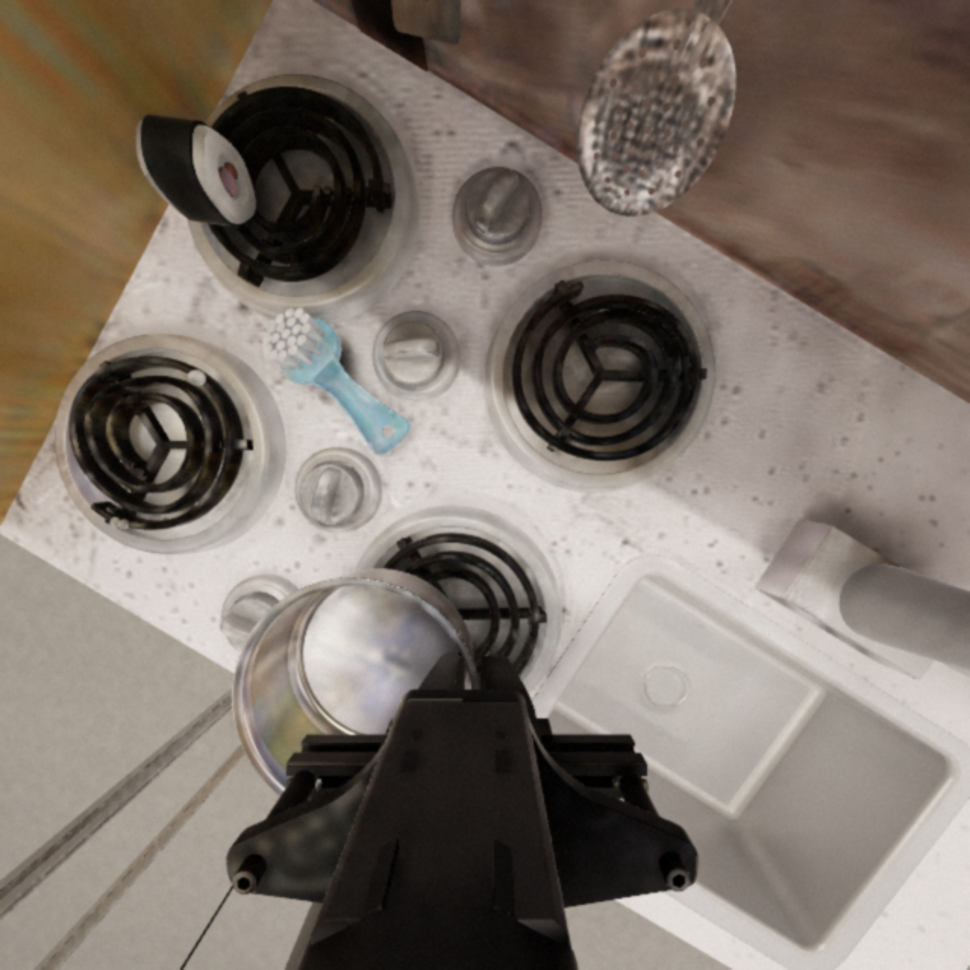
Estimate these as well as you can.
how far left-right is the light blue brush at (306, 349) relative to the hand Close to 9.0cm left.
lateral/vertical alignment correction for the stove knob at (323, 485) The move is 8.5cm left and 8.3cm up.
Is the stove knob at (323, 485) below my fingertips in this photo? No.
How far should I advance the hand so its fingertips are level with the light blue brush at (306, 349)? The light blue brush at (306, 349) is 2.8cm ahead.
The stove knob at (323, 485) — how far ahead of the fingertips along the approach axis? I'd say 3.4cm.
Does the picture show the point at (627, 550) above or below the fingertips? In the picture, the point at (627, 550) is above the fingertips.
